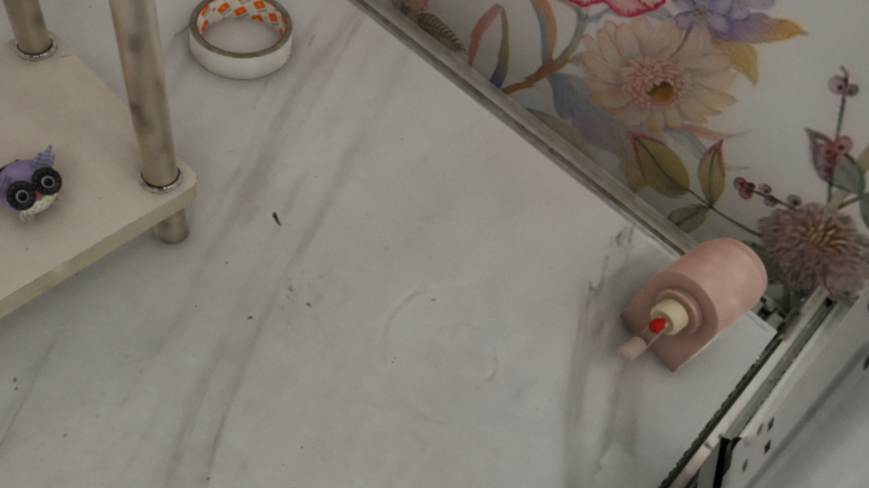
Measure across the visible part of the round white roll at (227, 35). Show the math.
Physical size ≈ 8.8 cm
Endpoints: (190, 35), (291, 35)
Apparent size = 291 - 190 = 101 px
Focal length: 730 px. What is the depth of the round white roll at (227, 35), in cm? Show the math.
Depth = focal length · physical size / apparent size = 730 · 8.8 / 101 = 63.6 cm
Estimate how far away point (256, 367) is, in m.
0.500
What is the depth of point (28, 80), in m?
0.528
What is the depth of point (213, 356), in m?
0.500
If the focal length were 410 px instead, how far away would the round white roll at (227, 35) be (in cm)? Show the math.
Depth = focal length · physical size / apparent size = 410 · 8.8 / 101 = 35.7 cm
